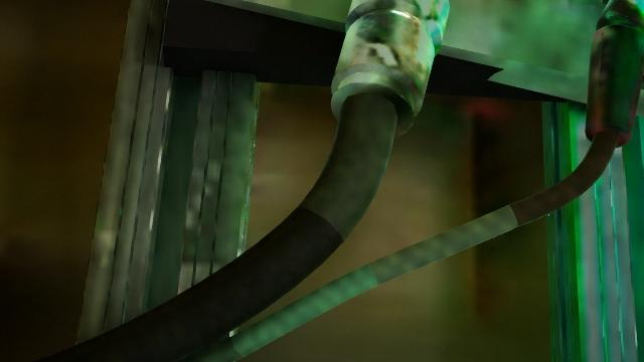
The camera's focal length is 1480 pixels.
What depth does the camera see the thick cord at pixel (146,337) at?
approximately 335 mm
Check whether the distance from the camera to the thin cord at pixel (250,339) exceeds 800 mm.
nope
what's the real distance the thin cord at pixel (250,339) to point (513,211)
approximately 68 mm
